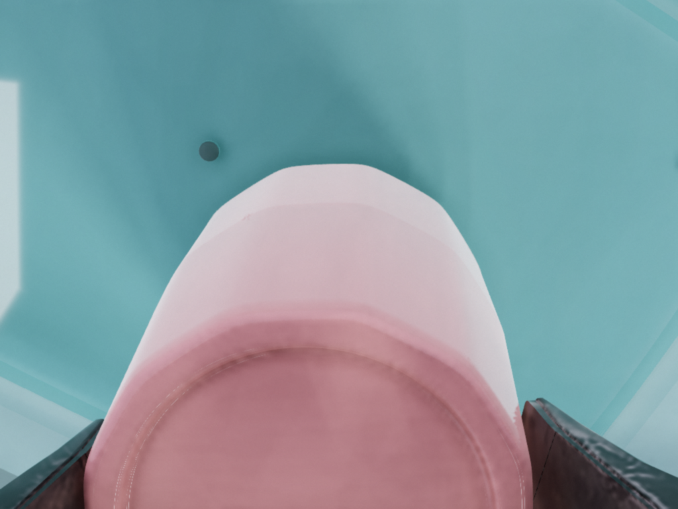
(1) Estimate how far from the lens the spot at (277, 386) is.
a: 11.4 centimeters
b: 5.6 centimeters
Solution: a
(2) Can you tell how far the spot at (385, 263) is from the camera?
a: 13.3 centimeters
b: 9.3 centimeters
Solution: a
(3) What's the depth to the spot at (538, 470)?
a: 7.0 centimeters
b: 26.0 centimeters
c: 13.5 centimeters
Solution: c
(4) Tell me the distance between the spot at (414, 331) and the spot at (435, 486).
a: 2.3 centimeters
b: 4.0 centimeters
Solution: a
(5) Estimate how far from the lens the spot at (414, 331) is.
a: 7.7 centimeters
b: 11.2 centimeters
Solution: b
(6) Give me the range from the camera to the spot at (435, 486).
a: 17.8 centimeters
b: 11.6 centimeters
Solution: b
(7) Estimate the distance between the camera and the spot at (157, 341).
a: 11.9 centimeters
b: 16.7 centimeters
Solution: a
